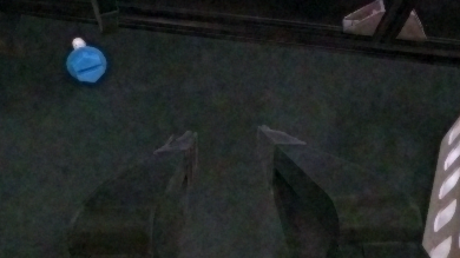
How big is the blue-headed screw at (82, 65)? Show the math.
True size ≈ 3.1 cm
Edges: (75, 77), (94, 48)
Size in the image = sqrt((94 - 75)^2 + (77 - 48)^2) = 35 px
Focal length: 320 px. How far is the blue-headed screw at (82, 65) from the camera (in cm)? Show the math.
Distance from the camera = focal length * true size / size in the image = 320 * 3.1 / 35 = 28.3 cm
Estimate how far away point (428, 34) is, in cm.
32.8
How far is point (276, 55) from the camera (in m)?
0.33
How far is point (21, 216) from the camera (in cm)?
22.5
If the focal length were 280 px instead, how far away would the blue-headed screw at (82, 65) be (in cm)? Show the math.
Distance from the camera = focal length * true size / size in the image = 280 * 3.1 / 35 = 24.8 cm
